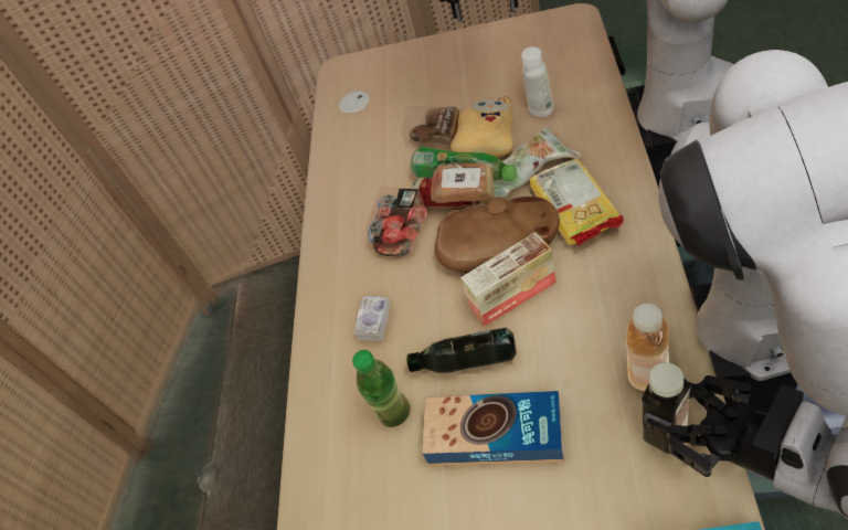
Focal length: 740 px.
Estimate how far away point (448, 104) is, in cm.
163.7
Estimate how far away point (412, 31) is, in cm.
214.1
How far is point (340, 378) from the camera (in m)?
1.273
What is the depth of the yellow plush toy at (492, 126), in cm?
153.6
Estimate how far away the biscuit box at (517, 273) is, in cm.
123.6
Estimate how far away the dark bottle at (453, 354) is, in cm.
120.3
